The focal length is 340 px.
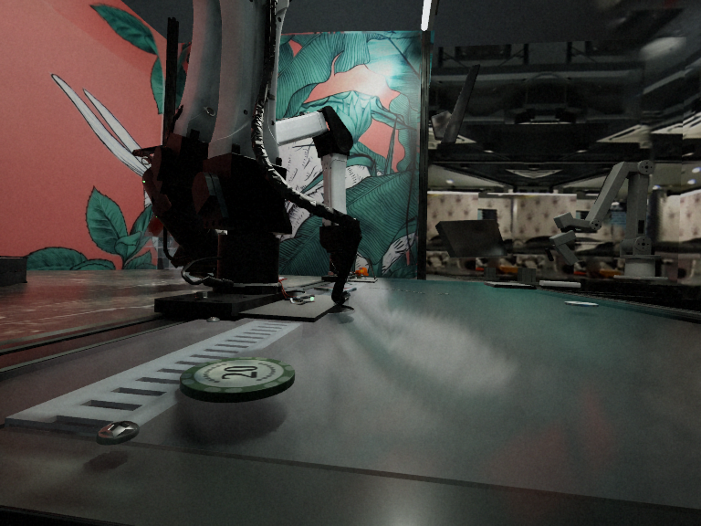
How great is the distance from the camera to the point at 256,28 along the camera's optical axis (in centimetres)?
34.0

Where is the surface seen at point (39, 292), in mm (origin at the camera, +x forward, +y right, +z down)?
(394, -365, 35)

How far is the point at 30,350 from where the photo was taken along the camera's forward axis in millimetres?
163

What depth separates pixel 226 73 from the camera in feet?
1.149

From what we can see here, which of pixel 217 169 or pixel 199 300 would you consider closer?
pixel 199 300

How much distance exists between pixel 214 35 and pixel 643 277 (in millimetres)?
1032

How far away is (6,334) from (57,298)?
20.0 centimetres

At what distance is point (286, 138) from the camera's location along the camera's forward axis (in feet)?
2.661

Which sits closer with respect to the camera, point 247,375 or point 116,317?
point 247,375

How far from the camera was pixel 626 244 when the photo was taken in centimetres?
88.2

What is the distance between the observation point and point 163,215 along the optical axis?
0.448 m

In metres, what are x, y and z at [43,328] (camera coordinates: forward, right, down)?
(0.209, -0.191, 0.041)

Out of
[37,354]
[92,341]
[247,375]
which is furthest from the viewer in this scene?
[92,341]

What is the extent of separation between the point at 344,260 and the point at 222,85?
0.776ft

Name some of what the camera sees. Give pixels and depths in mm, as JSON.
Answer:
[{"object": "green poker chip", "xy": [243, 385], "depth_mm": 109}]

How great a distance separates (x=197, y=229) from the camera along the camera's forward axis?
483 mm

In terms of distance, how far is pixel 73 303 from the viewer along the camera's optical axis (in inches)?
12.53

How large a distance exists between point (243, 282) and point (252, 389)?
23.1 cm
